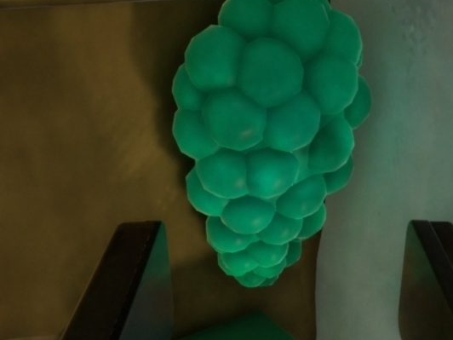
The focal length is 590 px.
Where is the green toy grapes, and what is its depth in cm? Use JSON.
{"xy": [259, 86], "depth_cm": 10.4}
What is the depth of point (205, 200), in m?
0.121
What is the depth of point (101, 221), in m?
0.128
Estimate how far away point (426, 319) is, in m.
0.083
